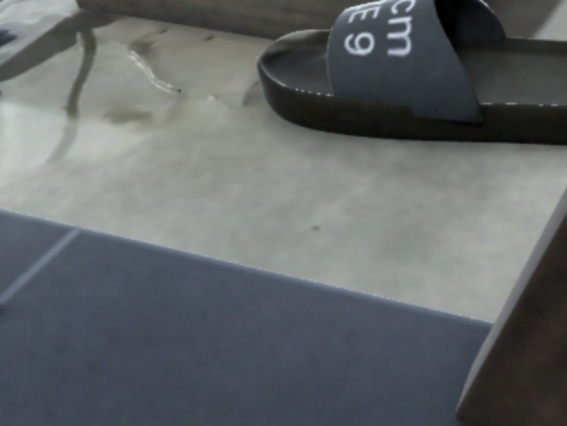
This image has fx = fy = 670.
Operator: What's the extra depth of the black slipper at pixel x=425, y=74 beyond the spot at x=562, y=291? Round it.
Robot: 21 cm
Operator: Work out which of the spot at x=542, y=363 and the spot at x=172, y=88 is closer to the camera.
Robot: The spot at x=542, y=363
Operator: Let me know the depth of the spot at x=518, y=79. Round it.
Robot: 40 cm
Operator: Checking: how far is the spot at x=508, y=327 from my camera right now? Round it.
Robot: 18 cm
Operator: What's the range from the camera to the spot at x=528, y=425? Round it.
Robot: 21 cm
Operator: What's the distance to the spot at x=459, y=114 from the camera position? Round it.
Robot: 37 cm
